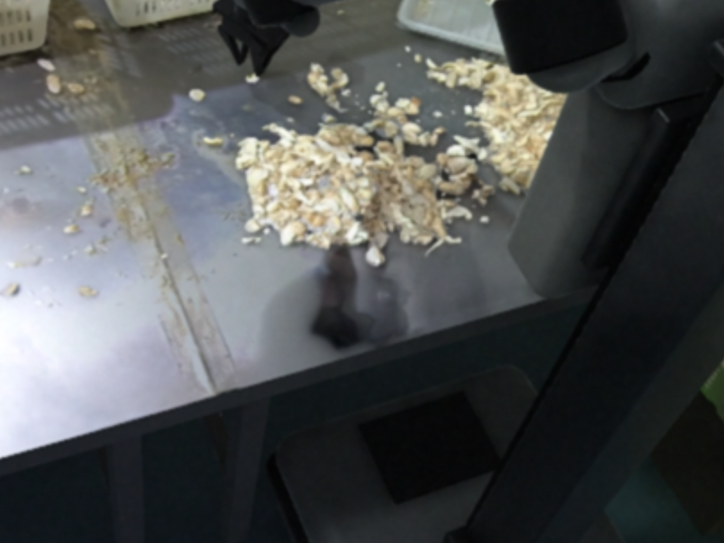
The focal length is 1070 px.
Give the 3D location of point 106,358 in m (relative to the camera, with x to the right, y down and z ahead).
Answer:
(-0.285, 0.097, 1.181)

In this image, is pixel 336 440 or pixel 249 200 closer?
pixel 249 200

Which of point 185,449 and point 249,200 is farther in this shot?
point 185,449

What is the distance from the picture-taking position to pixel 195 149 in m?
1.383

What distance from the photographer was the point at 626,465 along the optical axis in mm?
1274

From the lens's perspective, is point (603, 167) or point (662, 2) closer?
point (662, 2)

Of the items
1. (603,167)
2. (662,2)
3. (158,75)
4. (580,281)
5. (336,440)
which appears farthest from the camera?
(336,440)

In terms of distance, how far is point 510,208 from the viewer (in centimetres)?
140.1

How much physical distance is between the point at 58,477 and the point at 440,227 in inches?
35.49

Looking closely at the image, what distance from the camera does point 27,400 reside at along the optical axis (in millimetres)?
1136

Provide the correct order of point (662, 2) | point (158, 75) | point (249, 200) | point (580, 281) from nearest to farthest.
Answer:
point (662, 2)
point (580, 281)
point (249, 200)
point (158, 75)

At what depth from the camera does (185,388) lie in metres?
1.174

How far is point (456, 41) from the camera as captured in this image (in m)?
1.580

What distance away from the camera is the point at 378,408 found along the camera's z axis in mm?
1808

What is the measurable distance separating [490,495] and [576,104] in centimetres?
66.7

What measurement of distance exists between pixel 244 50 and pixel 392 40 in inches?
9.30

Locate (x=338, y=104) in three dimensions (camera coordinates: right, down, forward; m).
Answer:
(-0.032, -0.230, 1.464)

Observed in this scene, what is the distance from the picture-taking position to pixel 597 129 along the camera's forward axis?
38.31 inches

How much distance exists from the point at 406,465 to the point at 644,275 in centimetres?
80.0

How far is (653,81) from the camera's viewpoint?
2.969 ft

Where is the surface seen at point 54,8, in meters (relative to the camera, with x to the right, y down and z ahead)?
(-0.439, -0.377, 1.502)

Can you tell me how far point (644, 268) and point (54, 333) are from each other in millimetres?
639

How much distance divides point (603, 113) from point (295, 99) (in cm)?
58.9
